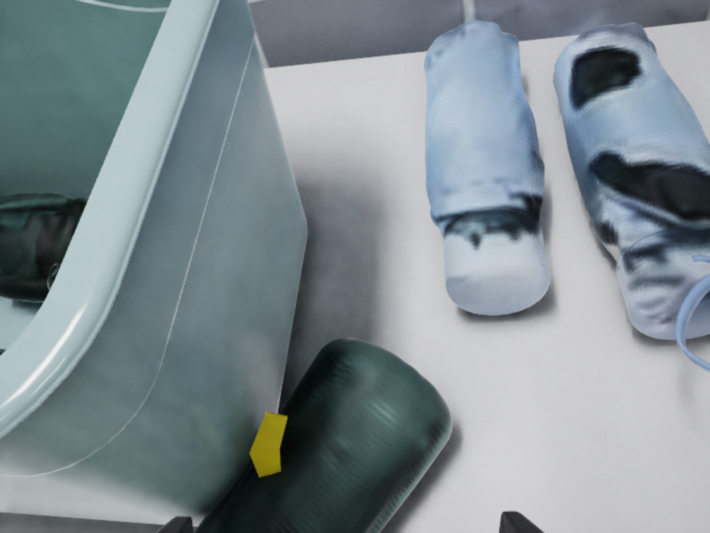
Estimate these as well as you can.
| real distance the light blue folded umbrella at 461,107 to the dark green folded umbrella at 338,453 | 0.178 meters |
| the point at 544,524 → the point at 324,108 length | 0.274 meters |
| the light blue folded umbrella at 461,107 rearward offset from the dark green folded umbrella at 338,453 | 0.080 meters |
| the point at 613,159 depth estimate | 0.273 meters |
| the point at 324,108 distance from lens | 0.394 meters |
